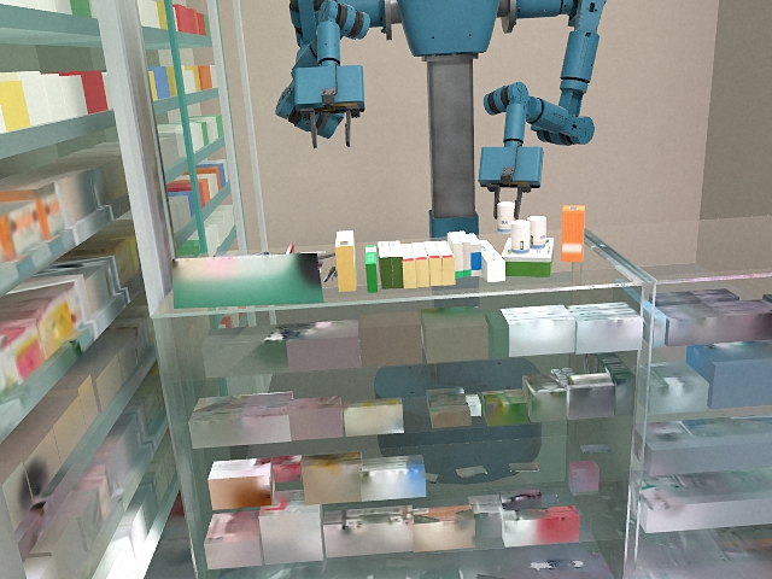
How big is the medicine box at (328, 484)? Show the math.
Real size ≈ 12.4 cm
Edge pixels: (304, 486), (360, 482)
Size in the image = √((360 - 304)² + (486 - 482)²) = 56 px
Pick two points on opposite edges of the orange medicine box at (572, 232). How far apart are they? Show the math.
Real size ≈ 12.7 cm
Edge pixels: (571, 261), (573, 205)
Size in the image = √((573 - 571)² + (261 - 205)²) = 56 px
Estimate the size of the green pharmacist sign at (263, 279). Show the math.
Real size ≈ 30.5 cm
Edge pixels: (172, 283), (320, 277)
Size in the image = √((320 - 172)² + (283 - 277)²) = 148 px
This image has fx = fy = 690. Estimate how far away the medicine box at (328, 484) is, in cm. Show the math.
Distance from the camera = focal length · real size / size in the image = 690 · 12.4 / 56 = 152.8 cm
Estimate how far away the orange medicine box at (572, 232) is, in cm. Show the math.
Distance from the camera = focal length · real size / size in the image = 690 · 12.7 / 56 = 156.5 cm
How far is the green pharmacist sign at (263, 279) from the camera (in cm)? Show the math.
Distance from the camera = focal length · real size / size in the image = 690 · 30.5 / 148 = 142.2 cm
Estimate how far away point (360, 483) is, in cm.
152.7
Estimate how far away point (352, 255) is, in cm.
143.5
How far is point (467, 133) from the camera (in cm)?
199.1
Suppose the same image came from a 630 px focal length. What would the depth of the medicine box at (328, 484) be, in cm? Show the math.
Distance from the camera = focal length · real size / size in the image = 630 · 12.4 / 56 = 139.5 cm
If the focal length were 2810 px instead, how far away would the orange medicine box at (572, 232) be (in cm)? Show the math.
Distance from the camera = focal length · real size / size in the image = 2810 · 12.7 / 56 = 637.3 cm
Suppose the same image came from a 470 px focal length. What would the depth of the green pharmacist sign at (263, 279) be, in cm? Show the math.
Distance from the camera = focal length · real size / size in the image = 470 · 30.5 / 148 = 96.9 cm
